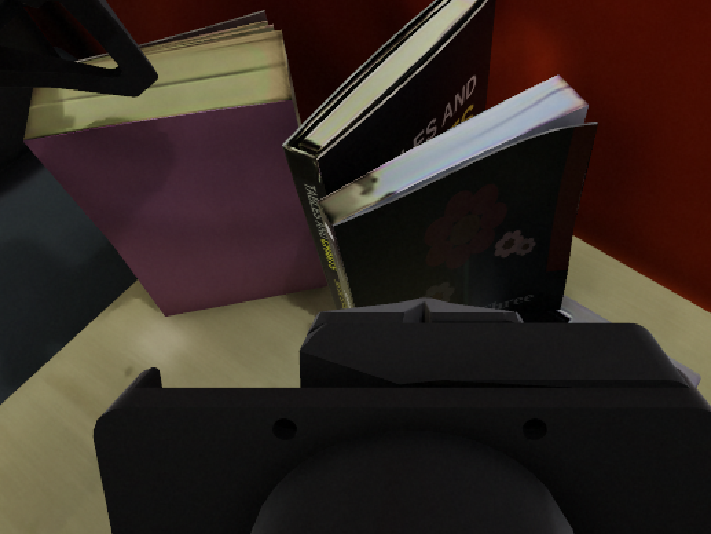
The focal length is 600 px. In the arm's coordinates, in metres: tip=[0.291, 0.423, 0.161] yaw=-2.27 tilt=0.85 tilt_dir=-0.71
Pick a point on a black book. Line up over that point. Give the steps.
Black book: pixel (432, 236)
Spot straight below the gripper: (430, 456)
Gap right in the picture ≈ 0.000 m
Gap up in the picture ≈ 0.080 m
Picture right, in the arm's axes = (cos(yaw), sin(yaw)) = (cos(-2.27), sin(-2.27)) = (-0.644, -0.765)
Picture up, in the arm's axes = (-sin(yaw), cos(yaw)) = (0.765, -0.644)
Move = gap right × picture right + gap up × picture up = 0.000 × (-0.644, -0.765) + 0.080 × (0.765, -0.644) = (0.061, -0.052) m
New position = tip + move = (0.291, 0.423) + (0.061, -0.052) = (0.352, 0.371) m
Length of the move = √(0.061² + (-0.052)²) = 0.080 m
Lined up before moving (within 0.02 m)? 0.080 ≥ 0.02, so no
